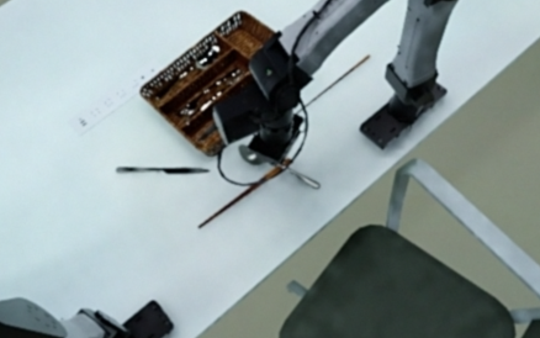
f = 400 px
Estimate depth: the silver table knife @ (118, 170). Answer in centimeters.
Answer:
87.4
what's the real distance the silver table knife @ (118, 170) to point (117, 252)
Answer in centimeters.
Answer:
18.7
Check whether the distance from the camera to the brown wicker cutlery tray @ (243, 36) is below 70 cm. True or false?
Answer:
false
